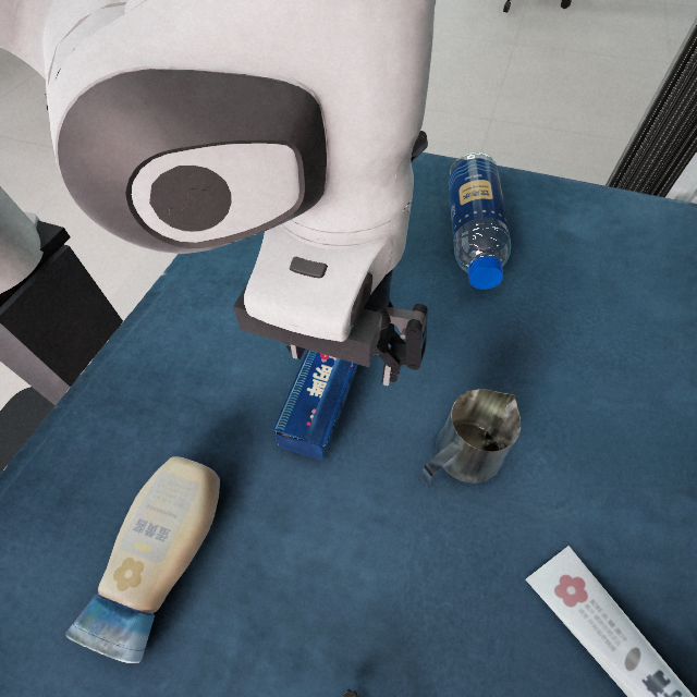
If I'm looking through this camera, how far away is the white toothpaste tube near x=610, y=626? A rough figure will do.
Approx. 36 centimeters.
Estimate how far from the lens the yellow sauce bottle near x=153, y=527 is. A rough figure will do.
Approx. 38 centimeters.
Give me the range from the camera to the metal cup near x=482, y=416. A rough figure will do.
Approx. 45 centimeters.
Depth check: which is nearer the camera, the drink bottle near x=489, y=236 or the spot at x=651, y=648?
The spot at x=651, y=648.
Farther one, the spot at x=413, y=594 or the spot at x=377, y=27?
The spot at x=413, y=594.
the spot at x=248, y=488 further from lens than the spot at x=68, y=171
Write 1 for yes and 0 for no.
1
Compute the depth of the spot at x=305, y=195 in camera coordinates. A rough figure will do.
Approx. 21 centimeters.
